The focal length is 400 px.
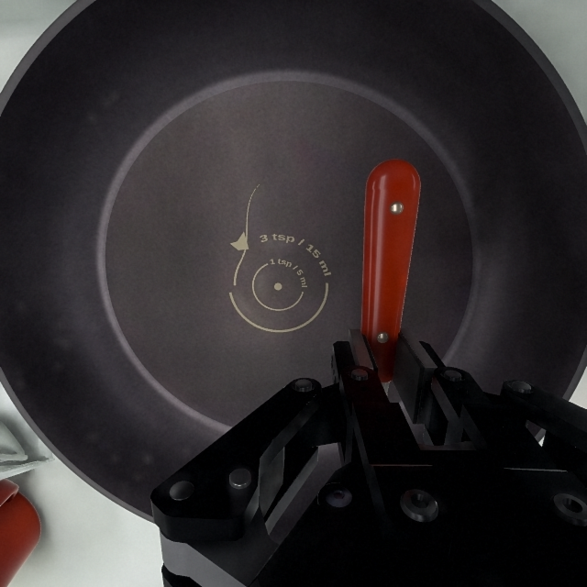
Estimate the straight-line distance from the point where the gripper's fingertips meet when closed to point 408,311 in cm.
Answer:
8.9

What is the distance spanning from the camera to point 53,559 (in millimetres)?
327

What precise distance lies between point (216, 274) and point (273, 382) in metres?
0.082

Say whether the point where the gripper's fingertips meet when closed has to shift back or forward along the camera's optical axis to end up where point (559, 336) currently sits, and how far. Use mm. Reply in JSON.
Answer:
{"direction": "forward", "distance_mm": 42}

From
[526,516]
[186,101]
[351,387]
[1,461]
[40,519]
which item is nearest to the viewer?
[526,516]

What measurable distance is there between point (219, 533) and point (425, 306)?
0.202 metres

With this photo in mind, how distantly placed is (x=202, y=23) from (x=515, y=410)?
208 mm

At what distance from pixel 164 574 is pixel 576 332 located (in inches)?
8.34

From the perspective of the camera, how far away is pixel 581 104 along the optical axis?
217mm

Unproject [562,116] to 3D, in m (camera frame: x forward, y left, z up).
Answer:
(0.171, -0.116, 0.076)

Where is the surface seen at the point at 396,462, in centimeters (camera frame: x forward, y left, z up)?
(8.0, -2.1, -3.4)

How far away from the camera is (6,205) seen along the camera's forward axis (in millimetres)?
200

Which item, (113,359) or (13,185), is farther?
(113,359)

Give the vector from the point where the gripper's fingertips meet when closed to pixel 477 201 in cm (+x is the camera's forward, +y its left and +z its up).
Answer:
(5.7, -7.0, 7.7)

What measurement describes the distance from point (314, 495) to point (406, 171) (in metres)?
0.217

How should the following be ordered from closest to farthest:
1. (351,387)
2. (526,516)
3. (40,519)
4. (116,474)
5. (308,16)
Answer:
(526,516) < (351,387) < (308,16) < (116,474) < (40,519)

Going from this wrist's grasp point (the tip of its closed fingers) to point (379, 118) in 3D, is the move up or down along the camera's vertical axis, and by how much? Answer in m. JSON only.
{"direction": "up", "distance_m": 0.120}

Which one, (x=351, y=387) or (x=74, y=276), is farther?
(x=74, y=276)

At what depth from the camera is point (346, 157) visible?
0.735 ft

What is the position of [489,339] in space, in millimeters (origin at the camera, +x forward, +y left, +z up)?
(244, -120, -28)

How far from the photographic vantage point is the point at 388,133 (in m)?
0.220

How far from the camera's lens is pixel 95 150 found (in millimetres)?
218

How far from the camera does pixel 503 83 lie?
182mm

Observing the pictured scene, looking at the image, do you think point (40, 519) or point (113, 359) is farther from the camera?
point (40, 519)

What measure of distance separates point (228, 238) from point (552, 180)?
173mm

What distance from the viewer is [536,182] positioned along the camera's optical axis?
0.661ft

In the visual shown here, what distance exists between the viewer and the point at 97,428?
9.68 inches
